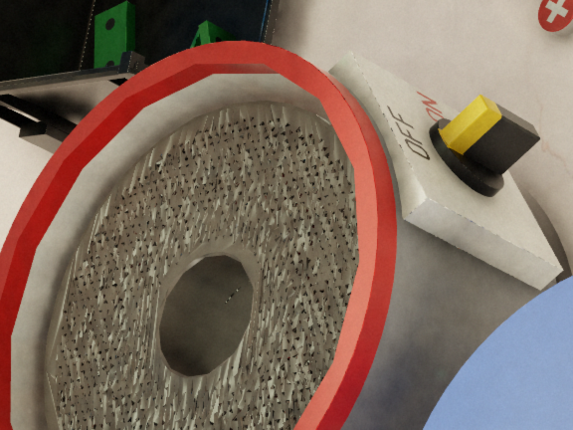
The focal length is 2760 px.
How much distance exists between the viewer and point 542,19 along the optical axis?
1269 mm

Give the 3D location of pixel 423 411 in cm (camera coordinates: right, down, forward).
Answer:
(5.6, 8.0, 112.7)

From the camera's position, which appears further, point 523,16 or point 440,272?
point 523,16

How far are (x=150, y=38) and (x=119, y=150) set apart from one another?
208 mm

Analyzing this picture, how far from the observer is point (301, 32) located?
138.9cm

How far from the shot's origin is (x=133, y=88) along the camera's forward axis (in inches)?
48.80

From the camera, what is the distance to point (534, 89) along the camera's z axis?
1.270 meters

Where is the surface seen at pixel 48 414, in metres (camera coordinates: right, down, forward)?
(-0.107, 0.090, 1.243)

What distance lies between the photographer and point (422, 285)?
112.3 cm

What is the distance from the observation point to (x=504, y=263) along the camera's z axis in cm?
116.5

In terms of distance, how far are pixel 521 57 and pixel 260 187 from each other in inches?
6.25

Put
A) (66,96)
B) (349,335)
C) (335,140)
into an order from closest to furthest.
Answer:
(349,335) → (335,140) → (66,96)

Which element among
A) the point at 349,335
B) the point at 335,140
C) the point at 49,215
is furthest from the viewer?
the point at 49,215

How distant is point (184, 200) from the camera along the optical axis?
1.231 meters

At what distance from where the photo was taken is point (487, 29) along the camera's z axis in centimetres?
130.3

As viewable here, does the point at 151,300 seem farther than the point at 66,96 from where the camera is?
No

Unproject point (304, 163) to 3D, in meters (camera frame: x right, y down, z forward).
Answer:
(0.008, -0.022, 1.186)

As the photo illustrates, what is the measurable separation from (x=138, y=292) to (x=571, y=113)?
0.695 ft

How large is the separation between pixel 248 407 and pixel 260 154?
0.383ft

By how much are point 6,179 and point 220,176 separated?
0.316 metres

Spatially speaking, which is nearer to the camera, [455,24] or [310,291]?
[310,291]

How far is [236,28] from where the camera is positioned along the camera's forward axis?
141.8 centimetres

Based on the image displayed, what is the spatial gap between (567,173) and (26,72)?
1.168 ft
